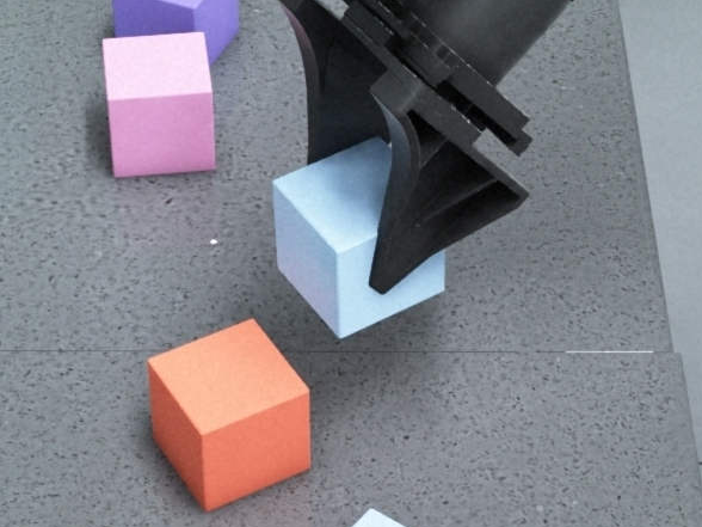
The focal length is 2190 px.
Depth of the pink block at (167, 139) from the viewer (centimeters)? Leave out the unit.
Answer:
116.5
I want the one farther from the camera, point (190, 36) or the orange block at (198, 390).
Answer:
point (190, 36)
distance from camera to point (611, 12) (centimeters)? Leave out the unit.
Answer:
129.5
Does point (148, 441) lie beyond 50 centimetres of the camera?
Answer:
Yep.
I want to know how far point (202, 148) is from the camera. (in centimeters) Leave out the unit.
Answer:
117.3
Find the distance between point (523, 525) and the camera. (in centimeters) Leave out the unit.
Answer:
100.0
